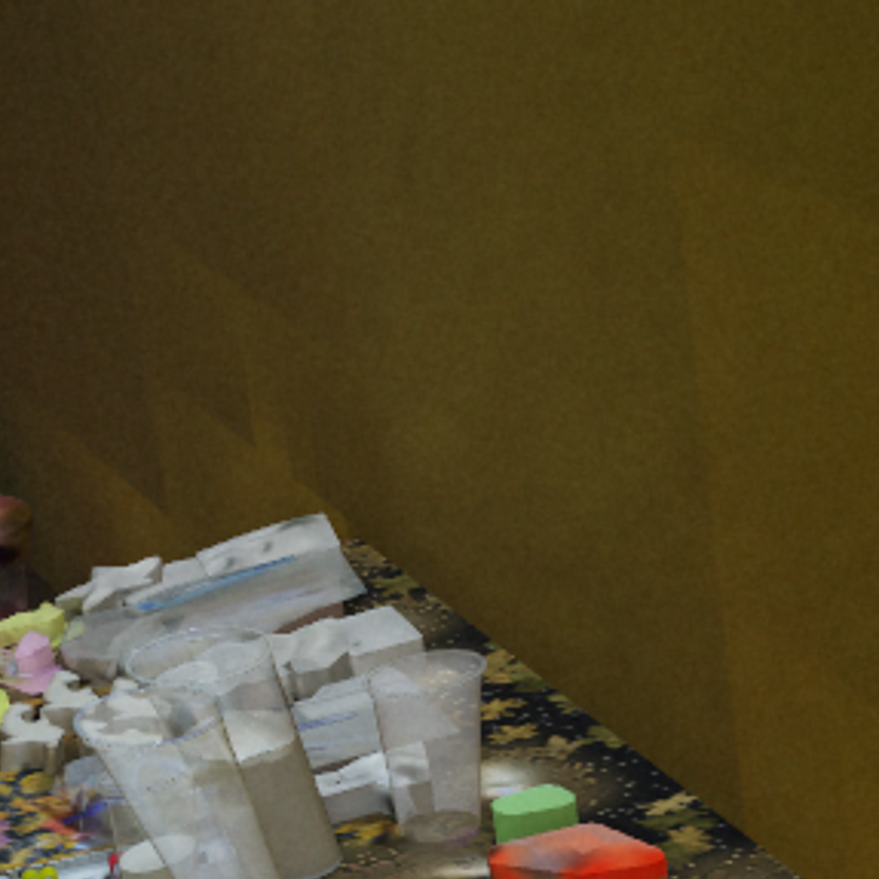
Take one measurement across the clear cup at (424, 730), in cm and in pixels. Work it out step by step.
Real size ≈ 10.6 cm
Endpoints: (424, 653), (424, 842)
Size in pixels = 842 - 653 = 189 px
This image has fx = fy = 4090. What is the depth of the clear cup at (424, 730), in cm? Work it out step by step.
Distance from the camera = focal length · real size / size in pixels = 4090 · 10.6 / 189 = 229.4 cm
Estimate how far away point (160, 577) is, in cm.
270.2
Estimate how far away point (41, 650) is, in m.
2.605
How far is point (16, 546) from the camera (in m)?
3.418
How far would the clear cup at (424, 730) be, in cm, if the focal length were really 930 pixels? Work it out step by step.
Distance from the camera = focal length · real size / size in pixels = 930 · 10.6 / 189 = 52.2 cm
